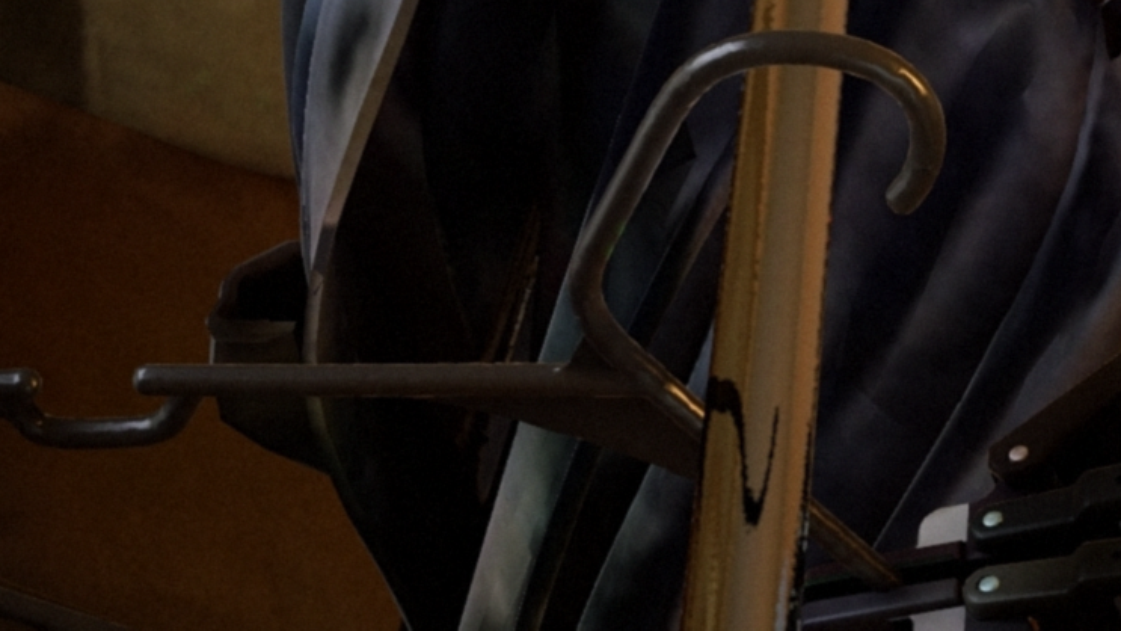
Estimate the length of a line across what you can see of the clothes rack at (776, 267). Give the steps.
Actual size ≈ 2.2 cm
Edge pixels: (712, 345), (820, 354)
Size in the image = √((820 − 712)² + (354 − 345)²) = 108 px
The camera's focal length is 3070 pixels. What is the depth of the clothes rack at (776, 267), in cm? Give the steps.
Distance from the camera = focal length × actual size / size in the image = 3070 × 2.2 / 108 = 62.5 cm
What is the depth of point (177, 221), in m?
2.25
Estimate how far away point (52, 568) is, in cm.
197.9
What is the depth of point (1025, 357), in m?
1.02
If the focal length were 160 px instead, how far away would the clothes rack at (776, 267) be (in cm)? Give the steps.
Distance from the camera = focal length × actual size / size in the image = 160 × 2.2 / 108 = 3.3 cm
